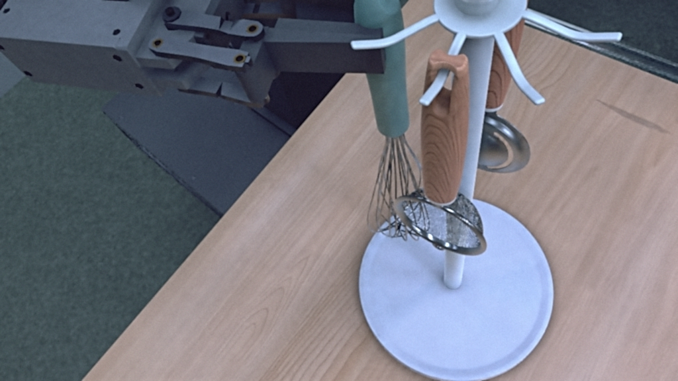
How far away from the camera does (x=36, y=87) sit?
177.0 centimetres

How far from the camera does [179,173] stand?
1.01 meters

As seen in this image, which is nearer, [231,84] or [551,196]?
[231,84]

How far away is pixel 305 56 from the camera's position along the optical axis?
0.867ft

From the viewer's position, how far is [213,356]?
23.09 inches

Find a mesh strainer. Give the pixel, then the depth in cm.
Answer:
(441,182), 28.2 cm

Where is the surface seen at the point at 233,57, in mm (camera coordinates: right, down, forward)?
(-51, -64, 251)

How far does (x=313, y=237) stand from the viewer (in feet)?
2.08

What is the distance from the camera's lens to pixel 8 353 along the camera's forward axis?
1.34m

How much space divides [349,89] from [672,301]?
461 mm

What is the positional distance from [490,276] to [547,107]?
24.6cm

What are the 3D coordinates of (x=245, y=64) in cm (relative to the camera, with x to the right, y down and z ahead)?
(-4.5, -6.0, 24.9)

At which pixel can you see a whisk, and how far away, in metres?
(383,102), 0.304 metres

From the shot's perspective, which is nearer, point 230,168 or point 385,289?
point 385,289

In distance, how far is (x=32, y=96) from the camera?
5.753ft

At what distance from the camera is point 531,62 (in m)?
0.71

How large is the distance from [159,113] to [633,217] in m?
0.89

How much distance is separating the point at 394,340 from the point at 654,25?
143.3 centimetres

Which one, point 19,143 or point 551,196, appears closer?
point 551,196
